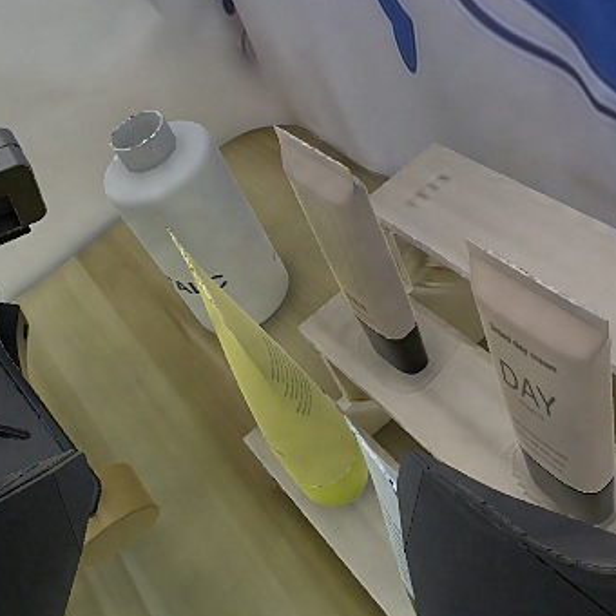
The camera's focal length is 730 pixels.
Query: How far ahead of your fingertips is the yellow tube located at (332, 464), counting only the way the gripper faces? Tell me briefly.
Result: 10.5 cm.
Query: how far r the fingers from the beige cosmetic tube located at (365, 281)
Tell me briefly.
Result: 14.4 cm from the fingertips.
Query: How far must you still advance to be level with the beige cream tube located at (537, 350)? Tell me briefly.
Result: The beige cream tube located at (537, 350): 4.7 cm.
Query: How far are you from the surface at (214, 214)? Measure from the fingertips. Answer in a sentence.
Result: It's 29.2 cm.
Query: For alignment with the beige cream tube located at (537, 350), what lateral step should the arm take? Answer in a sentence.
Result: It's 7.2 cm right.
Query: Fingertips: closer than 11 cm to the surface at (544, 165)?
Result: No.
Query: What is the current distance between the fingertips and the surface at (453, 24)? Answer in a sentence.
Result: That's about 26.2 cm.
